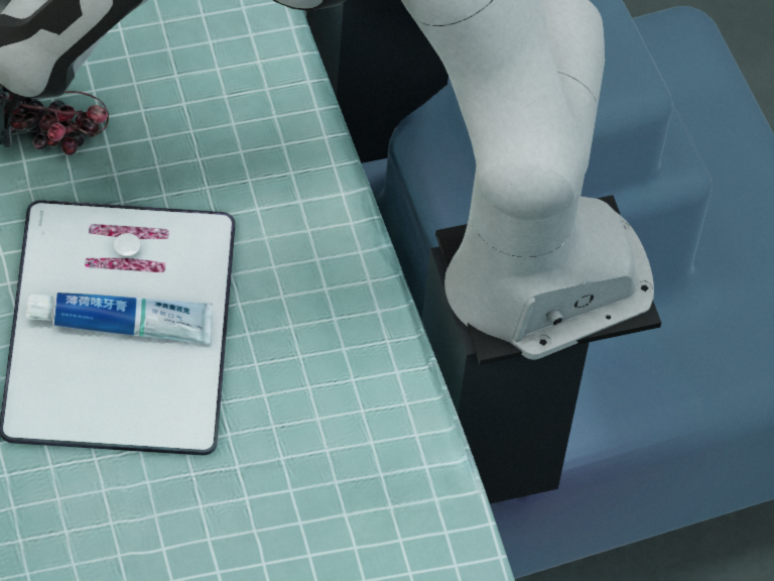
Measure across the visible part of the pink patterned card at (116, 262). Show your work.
Real size ~ 8.6 cm
Endpoints: (84, 261), (165, 266)
Size in pixels = sqrt((165 - 84)**2 + (266 - 261)**2) = 81 px
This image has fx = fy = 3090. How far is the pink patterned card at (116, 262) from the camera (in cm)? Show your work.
Distance = focal length * real size / size in pixels = 3090 * 8.6 / 81 = 328.1 cm
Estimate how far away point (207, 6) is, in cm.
351.4
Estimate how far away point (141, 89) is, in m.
3.446
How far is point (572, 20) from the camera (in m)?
3.043
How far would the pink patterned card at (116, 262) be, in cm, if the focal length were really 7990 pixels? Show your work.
Distance = focal length * real size / size in pixels = 7990 * 8.6 / 81 = 848.3 cm
